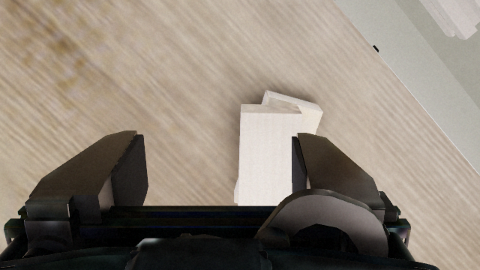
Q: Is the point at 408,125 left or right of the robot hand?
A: right
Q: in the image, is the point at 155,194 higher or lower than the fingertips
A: lower
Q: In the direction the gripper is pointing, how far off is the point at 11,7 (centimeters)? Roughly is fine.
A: about 7 cm
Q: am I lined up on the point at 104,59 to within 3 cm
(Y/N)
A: N
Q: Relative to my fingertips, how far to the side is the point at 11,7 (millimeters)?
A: left 104 mm
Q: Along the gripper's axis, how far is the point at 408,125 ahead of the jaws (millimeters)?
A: about 73 mm
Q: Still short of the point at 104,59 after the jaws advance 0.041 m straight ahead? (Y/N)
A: Y
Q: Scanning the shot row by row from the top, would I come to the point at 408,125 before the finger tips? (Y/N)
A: Y
